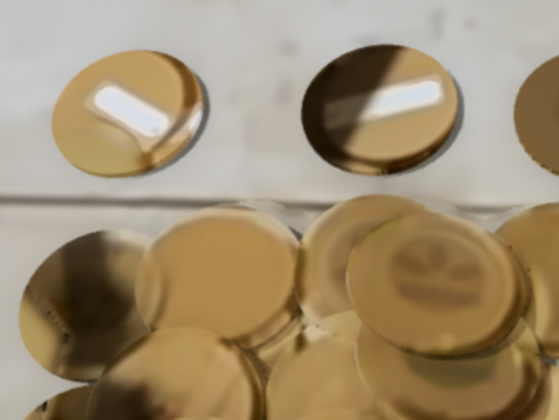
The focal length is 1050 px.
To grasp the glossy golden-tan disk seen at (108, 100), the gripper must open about 5.5 cm.
